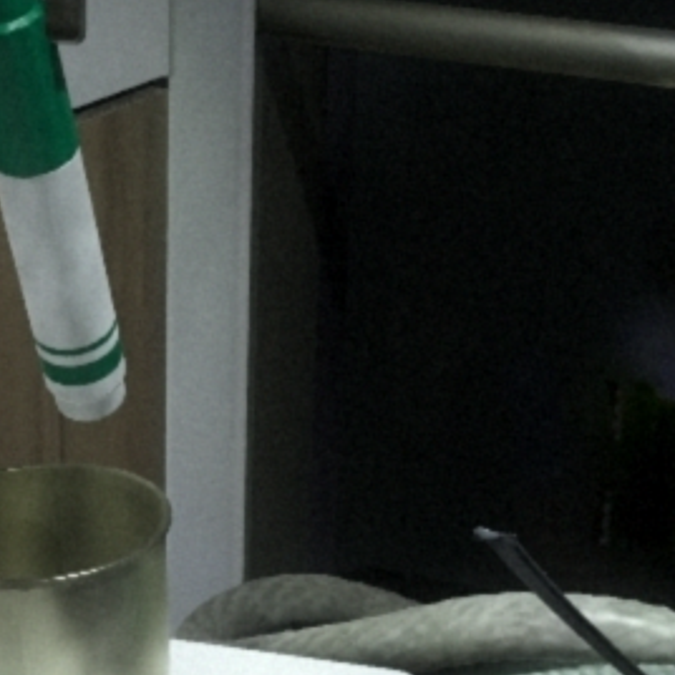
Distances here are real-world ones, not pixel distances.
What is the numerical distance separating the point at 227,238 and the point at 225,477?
19.6 centimetres

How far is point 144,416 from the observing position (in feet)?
3.94

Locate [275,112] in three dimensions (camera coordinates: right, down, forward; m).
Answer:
(-0.049, -0.178, 1.368)

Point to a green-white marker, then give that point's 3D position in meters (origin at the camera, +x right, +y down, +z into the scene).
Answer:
[59, 227], at (-0.057, -0.022, 0.353)

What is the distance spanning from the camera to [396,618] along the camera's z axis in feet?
1.59

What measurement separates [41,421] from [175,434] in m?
0.19

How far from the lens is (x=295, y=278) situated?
4.806ft

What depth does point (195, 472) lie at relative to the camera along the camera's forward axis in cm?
129.5

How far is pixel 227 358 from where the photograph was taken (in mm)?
1310

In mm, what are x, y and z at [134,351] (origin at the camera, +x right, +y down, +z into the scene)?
(-137, 9, 1169)

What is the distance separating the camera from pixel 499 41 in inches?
48.06

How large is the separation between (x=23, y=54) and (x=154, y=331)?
868mm

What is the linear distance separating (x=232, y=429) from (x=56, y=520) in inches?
35.79

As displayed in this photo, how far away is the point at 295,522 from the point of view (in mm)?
1567

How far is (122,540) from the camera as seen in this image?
430 mm

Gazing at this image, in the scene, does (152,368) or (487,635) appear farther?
(152,368)

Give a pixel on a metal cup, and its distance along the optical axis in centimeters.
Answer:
(54, 555), 43.7 centimeters

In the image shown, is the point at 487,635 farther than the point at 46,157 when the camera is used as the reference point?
Yes

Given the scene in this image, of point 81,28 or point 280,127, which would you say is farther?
point 280,127
